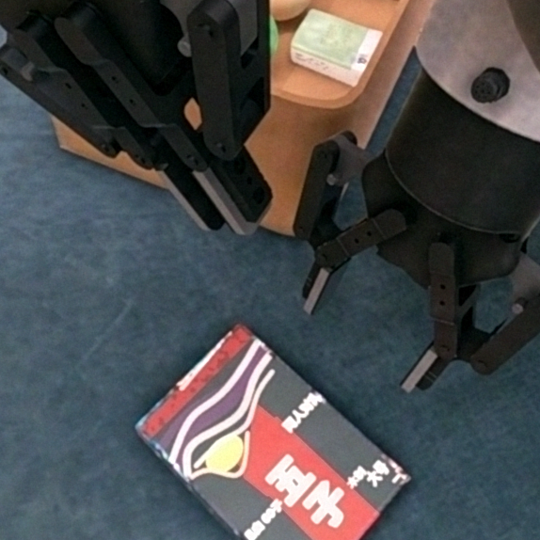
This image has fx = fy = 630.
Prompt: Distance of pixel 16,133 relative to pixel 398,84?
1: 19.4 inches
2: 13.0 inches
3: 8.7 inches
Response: 2: 13.0 inches

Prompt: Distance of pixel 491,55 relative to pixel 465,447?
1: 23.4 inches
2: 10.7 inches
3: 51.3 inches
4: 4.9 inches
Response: 2: 10.7 inches

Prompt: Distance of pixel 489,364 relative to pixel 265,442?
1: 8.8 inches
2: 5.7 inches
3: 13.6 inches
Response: 2: 5.7 inches

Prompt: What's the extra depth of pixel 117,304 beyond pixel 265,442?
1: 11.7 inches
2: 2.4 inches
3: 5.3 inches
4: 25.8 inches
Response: 2: 2.4 inches

